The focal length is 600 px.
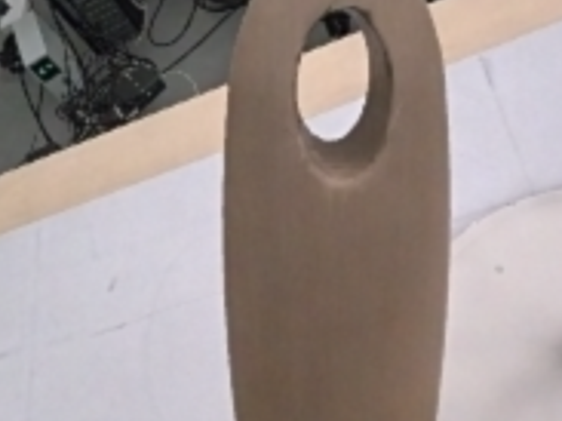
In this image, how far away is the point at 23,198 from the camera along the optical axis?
62.0cm

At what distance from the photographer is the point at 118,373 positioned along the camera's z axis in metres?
0.439

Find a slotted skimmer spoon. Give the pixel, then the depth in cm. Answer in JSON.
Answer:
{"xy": [333, 262], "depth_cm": 5.5}

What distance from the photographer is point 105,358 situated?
451 mm

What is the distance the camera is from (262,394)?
2.45 inches

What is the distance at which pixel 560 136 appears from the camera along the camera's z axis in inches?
15.91

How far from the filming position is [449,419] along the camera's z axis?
0.320 m
